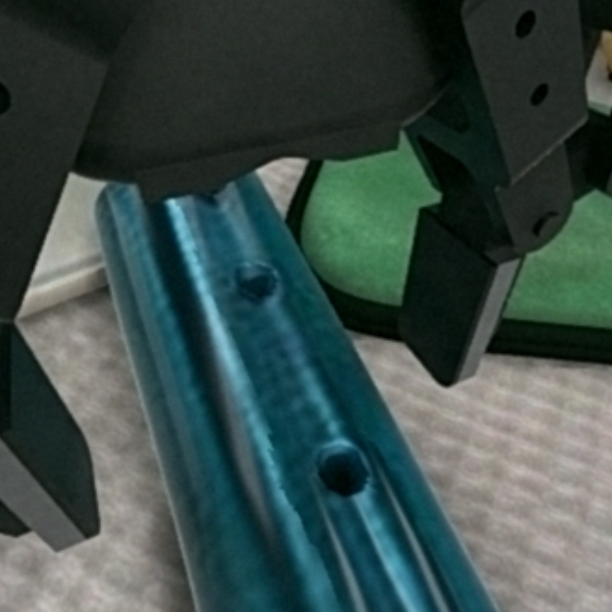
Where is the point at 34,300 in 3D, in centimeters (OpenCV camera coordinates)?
(-8.5, -0.2, 14.5)

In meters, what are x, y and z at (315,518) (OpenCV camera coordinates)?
(0.002, 0.041, 0.091)

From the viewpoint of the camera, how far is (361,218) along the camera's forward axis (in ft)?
0.54

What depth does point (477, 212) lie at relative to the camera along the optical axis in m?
0.08

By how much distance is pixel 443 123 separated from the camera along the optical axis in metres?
0.07

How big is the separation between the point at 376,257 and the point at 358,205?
0.03m

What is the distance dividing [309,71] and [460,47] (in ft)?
0.05

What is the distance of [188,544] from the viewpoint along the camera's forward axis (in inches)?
3.86

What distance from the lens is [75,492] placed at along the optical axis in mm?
77

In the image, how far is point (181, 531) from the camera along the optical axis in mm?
101

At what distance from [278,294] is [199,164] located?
0.254 feet

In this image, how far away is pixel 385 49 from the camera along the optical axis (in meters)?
0.05

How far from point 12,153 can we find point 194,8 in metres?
0.02

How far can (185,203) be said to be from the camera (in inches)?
5.35

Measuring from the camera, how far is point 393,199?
0.17 metres

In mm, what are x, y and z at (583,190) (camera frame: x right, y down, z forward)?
(51, -21, 85)

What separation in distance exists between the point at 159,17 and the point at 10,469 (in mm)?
58

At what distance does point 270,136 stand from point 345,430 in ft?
0.24
